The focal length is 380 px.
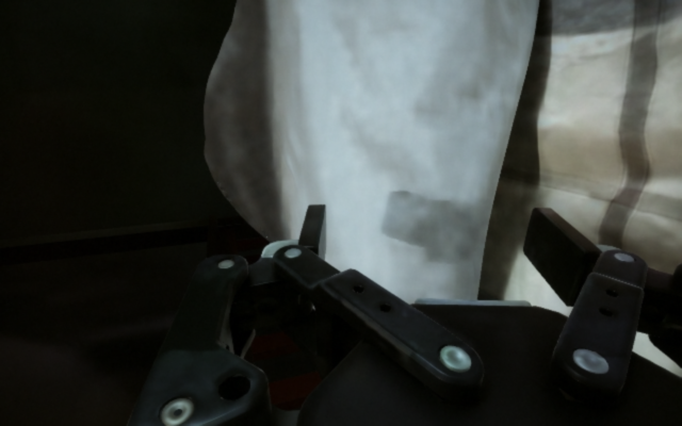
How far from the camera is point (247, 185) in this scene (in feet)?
1.24

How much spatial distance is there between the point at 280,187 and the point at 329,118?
0.367 ft

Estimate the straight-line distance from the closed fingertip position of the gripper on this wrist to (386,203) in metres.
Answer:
0.02

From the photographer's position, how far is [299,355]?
4.296ft

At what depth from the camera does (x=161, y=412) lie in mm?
65

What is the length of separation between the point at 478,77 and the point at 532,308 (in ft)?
0.36

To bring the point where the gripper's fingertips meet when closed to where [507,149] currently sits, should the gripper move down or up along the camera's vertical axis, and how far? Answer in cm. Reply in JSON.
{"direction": "up", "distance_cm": 3.7}

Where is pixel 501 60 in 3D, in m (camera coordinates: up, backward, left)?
(0.066, -0.163, -0.069)

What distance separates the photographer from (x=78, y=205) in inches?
38.34

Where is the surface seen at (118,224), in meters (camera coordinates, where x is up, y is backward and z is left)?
(-0.030, -1.016, 0.595)

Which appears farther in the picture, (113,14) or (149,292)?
(149,292)

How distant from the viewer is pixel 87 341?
3.558ft

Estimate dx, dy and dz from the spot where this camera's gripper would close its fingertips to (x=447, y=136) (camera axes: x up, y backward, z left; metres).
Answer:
(0.035, 0.000, -0.012)

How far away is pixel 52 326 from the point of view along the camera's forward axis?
1044 mm

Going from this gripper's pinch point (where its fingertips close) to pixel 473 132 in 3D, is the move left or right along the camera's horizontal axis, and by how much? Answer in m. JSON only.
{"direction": "right", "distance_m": 0.024}

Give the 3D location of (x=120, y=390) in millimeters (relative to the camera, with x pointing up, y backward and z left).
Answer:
(-541, -1158, 671)

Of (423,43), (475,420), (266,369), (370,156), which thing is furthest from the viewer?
(266,369)

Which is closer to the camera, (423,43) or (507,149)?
(423,43)

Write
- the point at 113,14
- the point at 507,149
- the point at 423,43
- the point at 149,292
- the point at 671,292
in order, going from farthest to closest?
the point at 149,292 > the point at 113,14 > the point at 507,149 > the point at 423,43 > the point at 671,292

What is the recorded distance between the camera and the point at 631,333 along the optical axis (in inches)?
3.08

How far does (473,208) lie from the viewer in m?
0.18

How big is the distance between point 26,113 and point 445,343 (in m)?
1.14

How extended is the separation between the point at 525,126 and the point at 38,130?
108.8cm

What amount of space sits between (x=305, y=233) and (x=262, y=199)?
0.777 ft

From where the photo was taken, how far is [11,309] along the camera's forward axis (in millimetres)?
1001

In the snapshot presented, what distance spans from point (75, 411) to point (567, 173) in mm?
1448

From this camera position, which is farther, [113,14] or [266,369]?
[266,369]
